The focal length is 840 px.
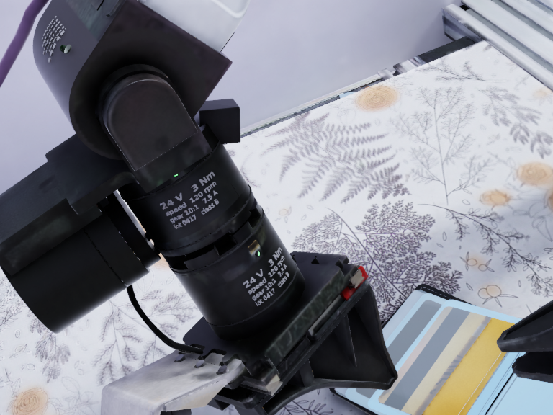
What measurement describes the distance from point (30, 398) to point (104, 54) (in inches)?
12.94

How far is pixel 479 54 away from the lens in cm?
78.1

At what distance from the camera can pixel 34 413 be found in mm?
569

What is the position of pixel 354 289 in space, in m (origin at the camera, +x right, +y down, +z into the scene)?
(0.042, 0.044, 0.457)

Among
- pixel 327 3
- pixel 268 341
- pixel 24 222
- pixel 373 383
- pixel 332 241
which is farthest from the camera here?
pixel 327 3

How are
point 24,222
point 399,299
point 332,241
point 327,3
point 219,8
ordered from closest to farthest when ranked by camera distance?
point 219,8 < point 24,222 < point 399,299 < point 332,241 < point 327,3

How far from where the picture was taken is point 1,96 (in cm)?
74.3

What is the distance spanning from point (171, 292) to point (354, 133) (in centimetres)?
21.9

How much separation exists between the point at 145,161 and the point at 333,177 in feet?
1.155

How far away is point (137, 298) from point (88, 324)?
0.041 m

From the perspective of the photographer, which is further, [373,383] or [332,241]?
[332,241]

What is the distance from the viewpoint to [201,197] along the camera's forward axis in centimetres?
40.1

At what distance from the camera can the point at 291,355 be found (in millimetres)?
434

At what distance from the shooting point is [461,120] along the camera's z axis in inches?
28.03

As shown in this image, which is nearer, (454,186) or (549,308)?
(549,308)

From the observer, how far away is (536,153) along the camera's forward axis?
660 mm

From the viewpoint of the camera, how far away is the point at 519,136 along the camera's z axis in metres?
0.681

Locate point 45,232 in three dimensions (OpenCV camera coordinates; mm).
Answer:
(-106, 11, 384)

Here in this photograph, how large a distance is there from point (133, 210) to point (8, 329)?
0.276 metres

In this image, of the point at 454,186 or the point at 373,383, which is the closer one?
the point at 373,383

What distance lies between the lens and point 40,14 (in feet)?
2.344

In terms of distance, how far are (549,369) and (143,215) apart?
9.09 inches

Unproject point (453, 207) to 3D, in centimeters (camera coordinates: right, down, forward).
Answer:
(13.3, 0.0, 63.4)
